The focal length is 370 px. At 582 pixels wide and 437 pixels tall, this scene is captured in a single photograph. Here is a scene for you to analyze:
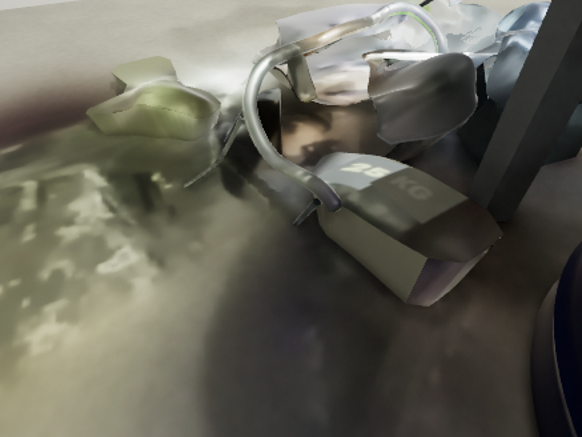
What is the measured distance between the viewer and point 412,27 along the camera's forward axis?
906 mm

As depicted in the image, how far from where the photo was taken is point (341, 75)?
2.859 feet

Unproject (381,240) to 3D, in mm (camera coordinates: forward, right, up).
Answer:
(440, 111, -22)

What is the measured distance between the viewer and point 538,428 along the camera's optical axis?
14.83 inches

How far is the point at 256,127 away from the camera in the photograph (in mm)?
545

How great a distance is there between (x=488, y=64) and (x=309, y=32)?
15.35 inches

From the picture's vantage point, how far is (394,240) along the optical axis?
41.8 centimetres

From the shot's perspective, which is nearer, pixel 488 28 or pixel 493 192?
pixel 493 192

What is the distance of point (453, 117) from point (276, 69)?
31.2cm

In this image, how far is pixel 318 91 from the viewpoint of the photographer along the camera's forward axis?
806 millimetres

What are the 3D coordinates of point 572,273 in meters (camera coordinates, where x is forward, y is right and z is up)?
(0.392, 0.309, -0.057)

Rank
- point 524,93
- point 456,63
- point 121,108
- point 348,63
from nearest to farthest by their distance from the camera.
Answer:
point 524,93 → point 456,63 → point 121,108 → point 348,63

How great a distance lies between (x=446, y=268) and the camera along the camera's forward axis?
391 mm

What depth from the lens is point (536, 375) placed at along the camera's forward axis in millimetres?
399

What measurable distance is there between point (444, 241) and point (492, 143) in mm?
197

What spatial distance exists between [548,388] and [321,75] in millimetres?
757

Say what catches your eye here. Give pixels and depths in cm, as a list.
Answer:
- curved metal tube [264,124]: 61.3 cm

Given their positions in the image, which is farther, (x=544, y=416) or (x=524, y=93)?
(x=524, y=93)
